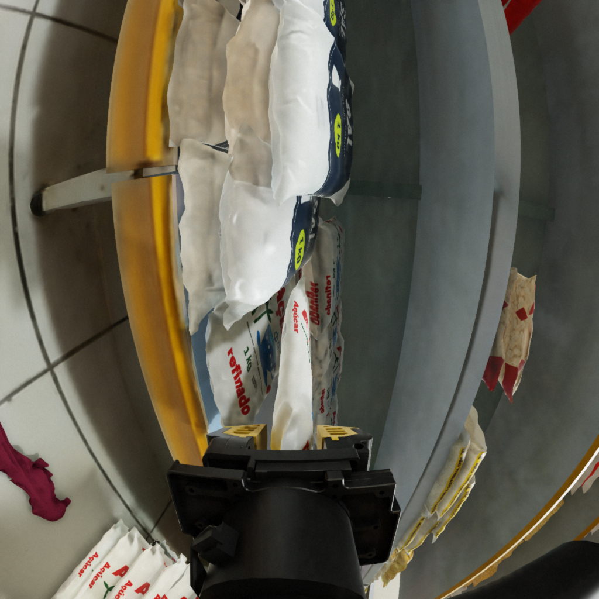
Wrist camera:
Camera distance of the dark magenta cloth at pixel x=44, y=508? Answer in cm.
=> 20.0 cm.
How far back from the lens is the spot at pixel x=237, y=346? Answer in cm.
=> 25.3 cm.
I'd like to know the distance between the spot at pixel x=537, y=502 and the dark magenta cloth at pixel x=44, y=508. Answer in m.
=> 0.857 m.
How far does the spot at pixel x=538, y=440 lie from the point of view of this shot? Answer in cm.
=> 44.7 cm.
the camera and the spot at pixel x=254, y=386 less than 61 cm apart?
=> Yes.
